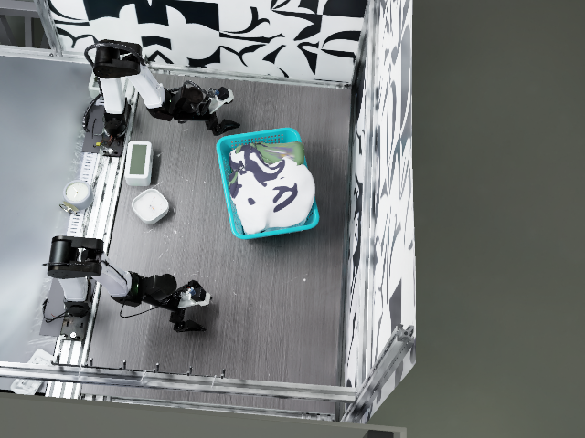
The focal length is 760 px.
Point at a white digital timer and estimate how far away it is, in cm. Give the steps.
Location: (141, 172)
Opposite edges: (136, 186), (141, 141)
Apparent size = √((141 - 136)² + (186 - 141)²) = 45 px
Real size ≈ 14.3 cm
Distance from the camera = focal length · real size / apparent size = 760 · 14.3 / 45 = 241.5 cm
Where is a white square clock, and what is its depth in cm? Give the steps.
Location: (143, 203)
Opposite edges: (140, 194), (160, 218)
Apparent size = √((160 - 140)² + (218 - 194)²) = 31 px
Real size ≈ 10.0 cm
Distance from the camera = focal length · real size / apparent size = 760 · 10.0 / 31 = 245.2 cm
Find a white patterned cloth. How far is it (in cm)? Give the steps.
Location: (284, 207)
Opposite edges: (230, 193), (313, 180)
Apparent size = √((313 - 230)² + (193 - 180)²) = 84 px
Real size ≈ 25.2 cm
Distance from the camera = focal length · real size / apparent size = 760 · 25.2 / 84 = 228.0 cm
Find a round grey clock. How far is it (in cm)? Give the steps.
Location: (80, 200)
Opposite edges: (65, 186), (87, 207)
Apparent size = √((87 - 65)² + (207 - 186)²) = 30 px
Real size ≈ 9.3 cm
Distance from the camera = focal length · real size / apparent size = 760 · 9.3 / 30 = 235.6 cm
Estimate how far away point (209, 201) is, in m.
2.385
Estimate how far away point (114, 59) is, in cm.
210.7
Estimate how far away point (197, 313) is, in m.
2.223
